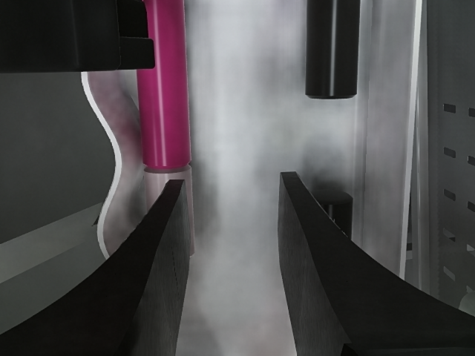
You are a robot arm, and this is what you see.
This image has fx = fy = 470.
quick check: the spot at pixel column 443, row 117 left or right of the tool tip right
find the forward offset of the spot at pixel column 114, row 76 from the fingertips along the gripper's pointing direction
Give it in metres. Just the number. 0.035
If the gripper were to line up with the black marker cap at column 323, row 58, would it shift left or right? right
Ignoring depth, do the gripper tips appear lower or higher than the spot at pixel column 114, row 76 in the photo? Lower.
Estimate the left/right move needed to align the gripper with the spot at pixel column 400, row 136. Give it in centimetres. 4.7 right
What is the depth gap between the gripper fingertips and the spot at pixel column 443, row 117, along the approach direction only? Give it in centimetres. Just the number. 27.8
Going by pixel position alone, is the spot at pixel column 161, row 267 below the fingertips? Yes.
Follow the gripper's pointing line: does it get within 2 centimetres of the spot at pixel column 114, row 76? No.
